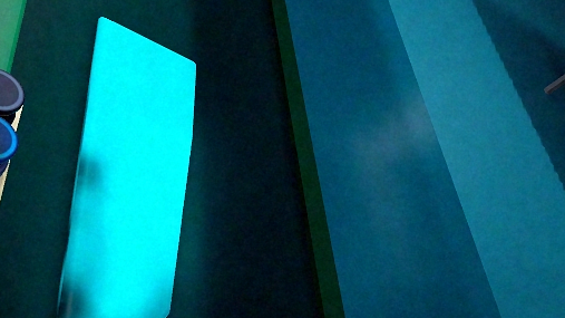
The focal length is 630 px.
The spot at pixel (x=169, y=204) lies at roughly 89.9 cm from the camera.
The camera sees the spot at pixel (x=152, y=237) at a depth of 84.4 cm.
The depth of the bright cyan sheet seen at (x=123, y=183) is 86.4 cm.
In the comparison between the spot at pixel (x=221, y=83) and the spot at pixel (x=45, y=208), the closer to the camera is the spot at pixel (x=45, y=208).
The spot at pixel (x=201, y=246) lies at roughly 91.5 cm from the camera.
